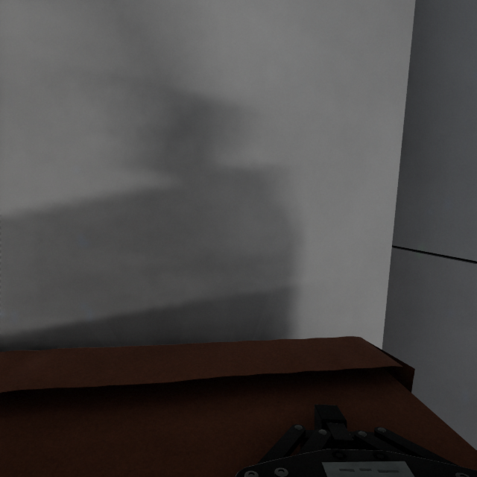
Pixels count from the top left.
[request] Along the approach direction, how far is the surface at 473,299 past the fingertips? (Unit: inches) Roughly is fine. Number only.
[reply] 10
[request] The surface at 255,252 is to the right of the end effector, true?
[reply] no
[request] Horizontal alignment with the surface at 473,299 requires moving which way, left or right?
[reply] right
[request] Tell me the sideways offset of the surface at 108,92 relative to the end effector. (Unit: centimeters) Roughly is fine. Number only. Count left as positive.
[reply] 14
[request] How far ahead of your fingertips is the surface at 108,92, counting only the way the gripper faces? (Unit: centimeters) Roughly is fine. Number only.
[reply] 5
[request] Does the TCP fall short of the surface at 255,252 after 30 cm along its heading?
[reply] no
